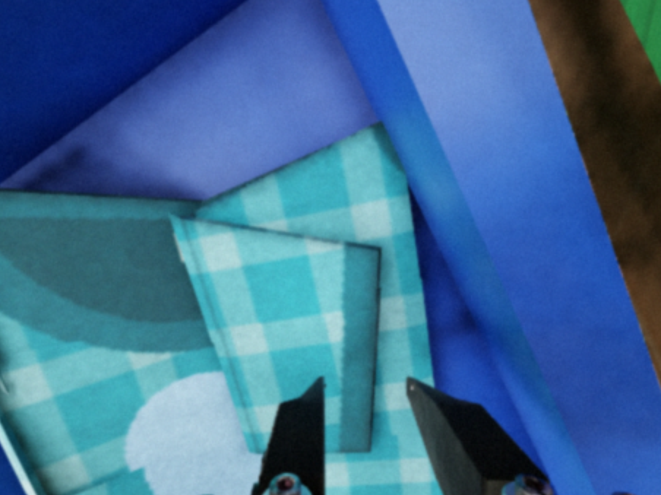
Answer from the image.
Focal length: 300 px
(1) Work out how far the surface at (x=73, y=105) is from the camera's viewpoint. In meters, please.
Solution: The surface at (x=73, y=105) sits about 0.110 m away.
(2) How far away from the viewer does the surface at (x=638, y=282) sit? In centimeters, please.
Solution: Around 12.5 cm.
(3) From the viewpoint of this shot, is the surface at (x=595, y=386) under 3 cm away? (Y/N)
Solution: N
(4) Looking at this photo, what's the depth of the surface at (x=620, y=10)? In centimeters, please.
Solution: It's roughly 10.4 cm from the lens.
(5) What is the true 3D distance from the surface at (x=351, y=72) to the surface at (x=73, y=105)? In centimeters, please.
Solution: They're about 10.1 cm apart.
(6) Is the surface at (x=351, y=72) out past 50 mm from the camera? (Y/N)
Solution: Y
